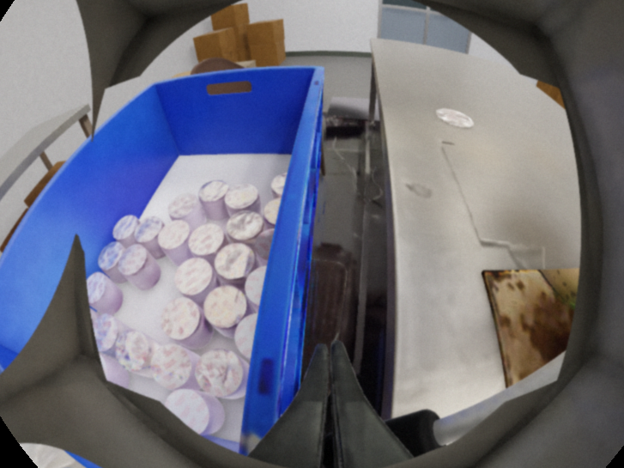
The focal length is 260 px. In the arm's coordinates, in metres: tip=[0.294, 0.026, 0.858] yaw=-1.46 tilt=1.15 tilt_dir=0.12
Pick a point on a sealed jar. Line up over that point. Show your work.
Sealed jar: at (137, 262)
Spot straight below the gripper: (329, 403)
Error right in the picture ≈ -0.313 m
Error up in the picture ≈ 0.145 m
Picture right, in the arm's axes = (cos(yaw), sin(yaw)) = (cos(-1.46), sin(-1.46)) = (0.111, -0.994)
Picture up, in the arm's axes = (-sin(yaw), cos(yaw)) = (0.994, 0.111)
Move = error right · picture right + error up · picture up = -0.313 · (0.111, -0.994) + 0.145 · (0.994, 0.111) = (0.109, 0.327) m
New position = tip + move = (0.294, 0.026) + (0.109, 0.327) = (0.403, 0.353) m
Length of the move = √(0.109² + 0.327²) = 0.345 m
Lined up already (within 0.02 m)? 0.345 ≥ 0.02, so no
